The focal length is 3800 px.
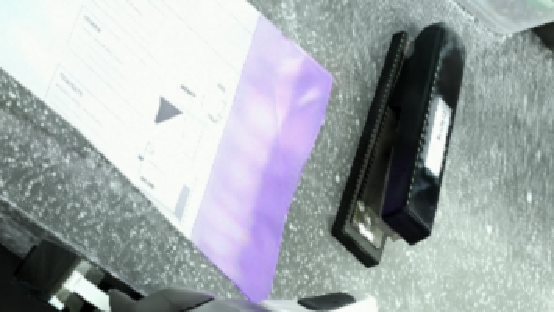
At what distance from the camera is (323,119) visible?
7.610ft

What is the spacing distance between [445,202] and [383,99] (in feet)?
0.272

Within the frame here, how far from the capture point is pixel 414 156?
2.291 meters

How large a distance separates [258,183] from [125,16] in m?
0.132

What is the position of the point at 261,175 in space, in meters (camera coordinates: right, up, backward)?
(-0.009, -0.012, -2.258)

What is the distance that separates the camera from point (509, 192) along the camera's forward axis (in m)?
2.438

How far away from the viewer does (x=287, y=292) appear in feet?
7.378

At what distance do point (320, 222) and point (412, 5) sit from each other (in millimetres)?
196

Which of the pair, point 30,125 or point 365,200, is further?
point 365,200

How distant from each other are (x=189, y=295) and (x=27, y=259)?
105mm

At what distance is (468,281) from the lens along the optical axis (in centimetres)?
238.0

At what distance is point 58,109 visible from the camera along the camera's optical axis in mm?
2143

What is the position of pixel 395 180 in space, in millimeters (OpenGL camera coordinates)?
(71, -15, -2286)

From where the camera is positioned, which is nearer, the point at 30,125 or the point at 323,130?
the point at 30,125

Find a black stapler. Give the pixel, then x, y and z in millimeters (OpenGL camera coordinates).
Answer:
[423, 67], at (91, 54, -2351)

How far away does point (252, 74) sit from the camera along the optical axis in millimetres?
2277

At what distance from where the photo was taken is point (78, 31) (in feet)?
7.133
